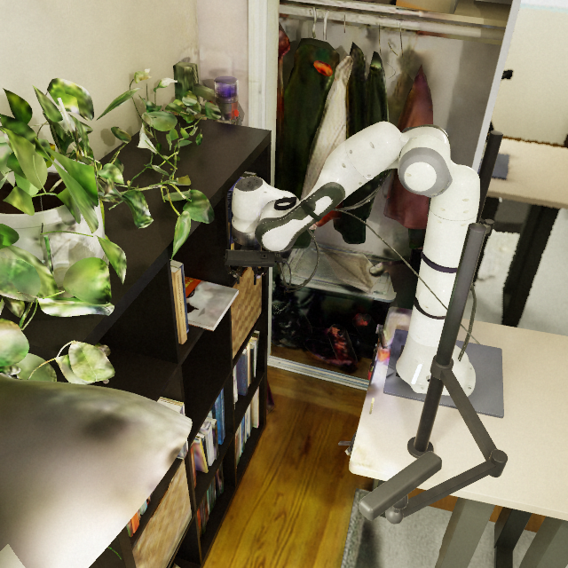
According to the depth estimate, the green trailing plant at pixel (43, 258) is 1.10 meters from the camera.
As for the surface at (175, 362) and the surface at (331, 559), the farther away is the surface at (331, 559).
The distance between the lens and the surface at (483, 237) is 1.12 meters.
